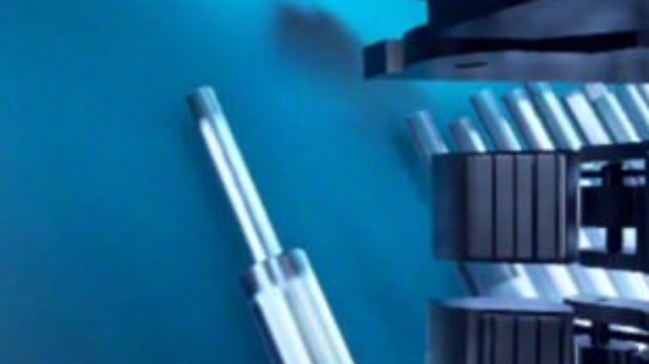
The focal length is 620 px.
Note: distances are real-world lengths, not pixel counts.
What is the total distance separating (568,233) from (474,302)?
0.076 ft

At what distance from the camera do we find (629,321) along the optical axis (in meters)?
0.12

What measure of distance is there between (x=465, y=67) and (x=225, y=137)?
8.2cm

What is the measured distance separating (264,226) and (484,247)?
44 mm

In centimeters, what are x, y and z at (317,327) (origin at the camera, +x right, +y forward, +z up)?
(-0.2, 12.7, -2.9)

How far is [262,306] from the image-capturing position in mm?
128

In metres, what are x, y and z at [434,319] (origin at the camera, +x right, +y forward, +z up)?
(0.020, 0.122, -0.026)

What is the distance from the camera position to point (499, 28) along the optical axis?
0.178ft

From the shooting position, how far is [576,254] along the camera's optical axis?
0.14 m

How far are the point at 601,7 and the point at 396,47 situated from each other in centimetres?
2.1

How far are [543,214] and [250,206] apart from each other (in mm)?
58

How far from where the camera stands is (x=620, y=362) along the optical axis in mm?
125

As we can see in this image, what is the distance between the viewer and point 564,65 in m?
0.07

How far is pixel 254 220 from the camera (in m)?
0.14

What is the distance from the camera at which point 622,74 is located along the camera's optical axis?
79 mm

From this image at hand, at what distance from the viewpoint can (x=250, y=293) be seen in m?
0.13

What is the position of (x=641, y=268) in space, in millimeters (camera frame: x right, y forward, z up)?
(57, 130, -17)
